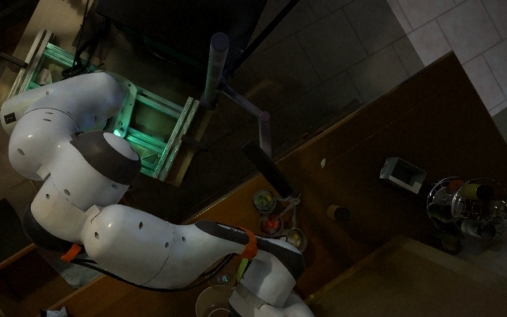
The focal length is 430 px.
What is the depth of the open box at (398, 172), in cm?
125.9
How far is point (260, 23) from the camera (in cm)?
218.6
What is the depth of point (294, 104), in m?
2.203
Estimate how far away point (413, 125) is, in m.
1.361
